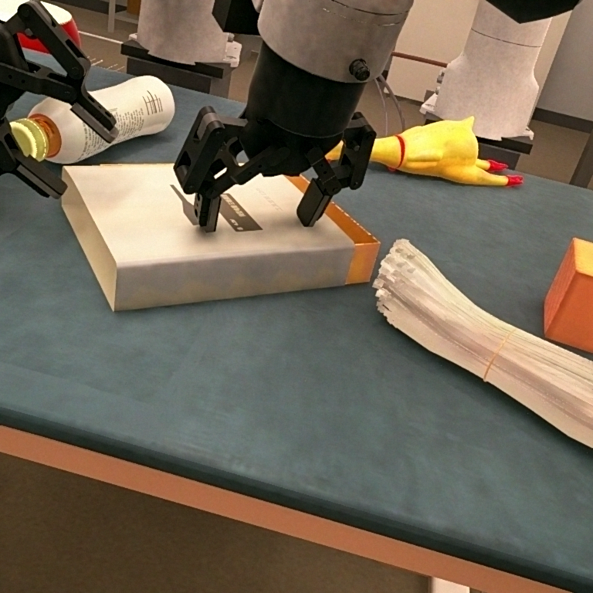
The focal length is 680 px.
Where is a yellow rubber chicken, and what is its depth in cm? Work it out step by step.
Position in the image: (455, 156)
Edge pixels: (445, 179), (450, 121)
Span in pixels = √((450 − 445)² + (179 − 121)²) = 58 px
Actual span ≈ 7.2 cm
Depth = focal length × actual span ÷ span in pixels = 680 × 7.2 ÷ 58 = 84.4 cm
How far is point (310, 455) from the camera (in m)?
0.407
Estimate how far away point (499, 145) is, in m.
1.068
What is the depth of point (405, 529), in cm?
37.9
